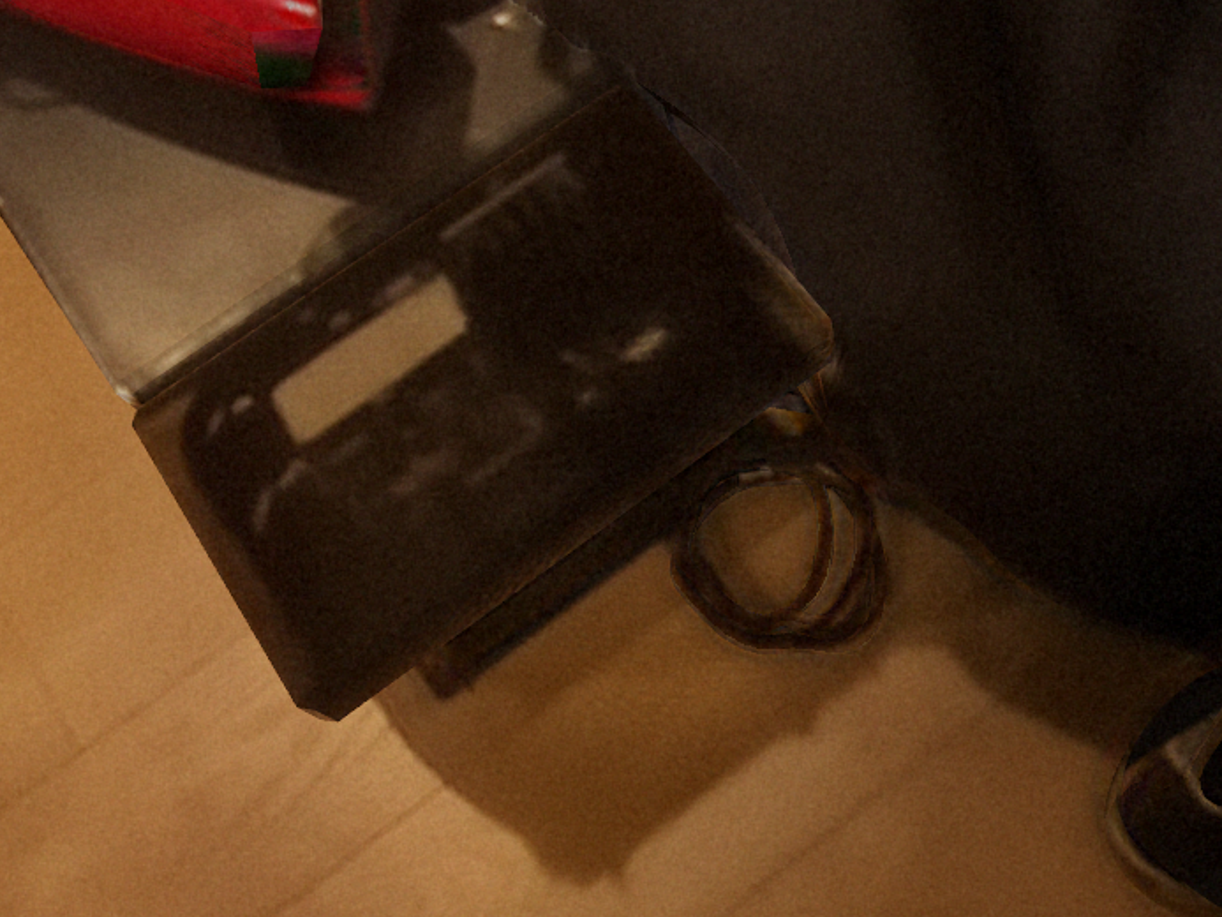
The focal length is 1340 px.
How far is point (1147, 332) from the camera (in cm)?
38.2
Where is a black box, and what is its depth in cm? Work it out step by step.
Pixel: (360, 517)
Endpoints: (220, 577), (733, 204)
Span in the image = √((733 - 220)² + (577 - 204)²) = 634 px
Physical span ≈ 14.7 cm
Distance from the camera = focal length · physical span / span in the image = 1340 · 14.7 / 634 = 31.1 cm
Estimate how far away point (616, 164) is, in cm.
32.9
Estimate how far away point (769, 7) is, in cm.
30.2
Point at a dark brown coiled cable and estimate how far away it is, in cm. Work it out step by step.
Pixel: (760, 632)
Endpoints: (671, 554), (886, 559)
Span in the image = √((886 - 671)² + (559 - 554)²) = 215 px
Physical span ≈ 8.7 cm
Distance from the camera = focal length · physical span / span in the image = 1340 · 8.7 / 215 = 54.2 cm
